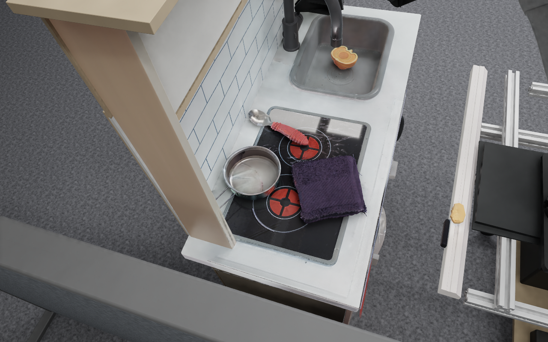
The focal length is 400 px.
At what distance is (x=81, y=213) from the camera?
1436 millimetres

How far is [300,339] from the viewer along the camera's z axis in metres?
0.306

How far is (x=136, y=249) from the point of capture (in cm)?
133.8

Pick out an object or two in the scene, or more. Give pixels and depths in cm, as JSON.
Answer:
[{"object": "orange pumpkin", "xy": [344, 56], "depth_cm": 87.6}, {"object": "silver pot", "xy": [243, 168], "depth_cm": 69.5}, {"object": "spoon", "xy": [290, 133], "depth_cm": 70.9}, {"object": "purple towel", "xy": [320, 195], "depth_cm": 64.0}]

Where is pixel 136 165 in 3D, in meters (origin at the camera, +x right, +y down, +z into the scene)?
(-0.526, -0.022, 1.528)

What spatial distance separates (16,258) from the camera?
0.365 m

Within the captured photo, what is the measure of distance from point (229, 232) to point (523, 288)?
0.912m

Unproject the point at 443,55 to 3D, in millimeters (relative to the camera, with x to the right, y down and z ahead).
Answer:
(719, -490, 1688)

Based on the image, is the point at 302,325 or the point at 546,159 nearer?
the point at 302,325

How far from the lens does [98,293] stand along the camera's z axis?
1.116 ft

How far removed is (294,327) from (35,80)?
197.8cm

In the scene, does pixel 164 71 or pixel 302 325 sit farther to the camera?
pixel 164 71

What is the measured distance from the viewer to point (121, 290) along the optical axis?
340 mm

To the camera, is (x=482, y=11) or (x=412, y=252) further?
(x=482, y=11)

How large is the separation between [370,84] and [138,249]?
0.930m

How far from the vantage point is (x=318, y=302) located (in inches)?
29.24

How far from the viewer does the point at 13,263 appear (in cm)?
36.3

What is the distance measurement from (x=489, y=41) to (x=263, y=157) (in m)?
1.478
